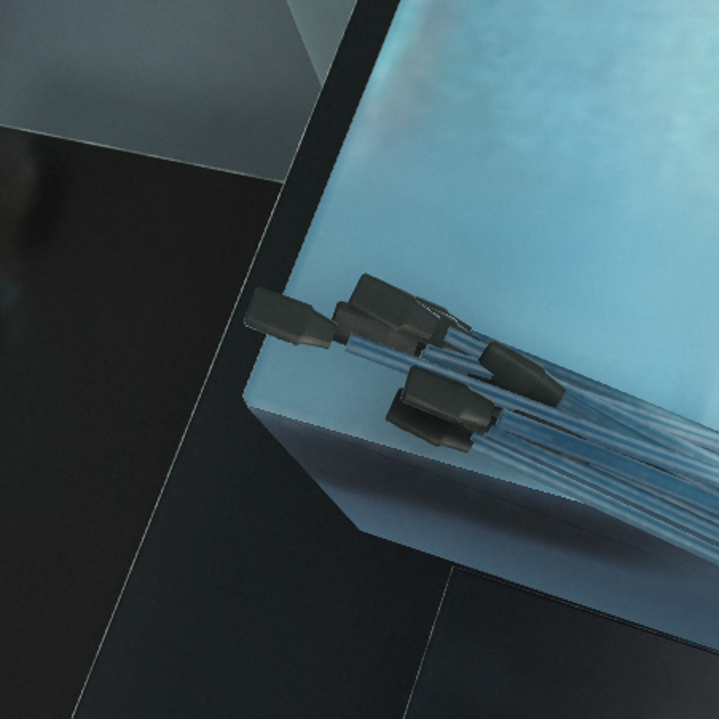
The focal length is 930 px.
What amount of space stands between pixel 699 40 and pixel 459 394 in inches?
4.20

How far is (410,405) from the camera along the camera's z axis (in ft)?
0.59

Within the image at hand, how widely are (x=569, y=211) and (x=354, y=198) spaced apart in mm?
49

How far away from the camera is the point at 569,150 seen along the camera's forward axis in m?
0.22

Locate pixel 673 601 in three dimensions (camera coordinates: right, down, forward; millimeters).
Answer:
(86, 66, 255)

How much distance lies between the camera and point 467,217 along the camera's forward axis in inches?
8.53

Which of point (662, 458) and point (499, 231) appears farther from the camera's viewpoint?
point (499, 231)

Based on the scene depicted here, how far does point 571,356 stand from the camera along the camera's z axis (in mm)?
199

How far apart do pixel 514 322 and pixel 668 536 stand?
0.06m

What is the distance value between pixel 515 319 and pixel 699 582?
0.254 feet

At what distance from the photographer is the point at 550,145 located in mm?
219

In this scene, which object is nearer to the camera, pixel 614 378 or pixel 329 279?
pixel 614 378

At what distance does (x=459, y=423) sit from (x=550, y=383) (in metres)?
0.02

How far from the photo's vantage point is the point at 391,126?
23.1 centimetres

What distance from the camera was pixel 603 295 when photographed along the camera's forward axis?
0.20 metres

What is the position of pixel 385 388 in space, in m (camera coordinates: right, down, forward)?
(0.006, 0.007, 0.205)

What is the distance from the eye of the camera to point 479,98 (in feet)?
0.75

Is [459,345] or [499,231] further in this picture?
[499,231]

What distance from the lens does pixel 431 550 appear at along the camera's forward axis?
328mm

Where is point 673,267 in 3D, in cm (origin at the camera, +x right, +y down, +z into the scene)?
(6.6, -1.8, 20.2)

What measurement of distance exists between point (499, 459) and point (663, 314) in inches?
1.96
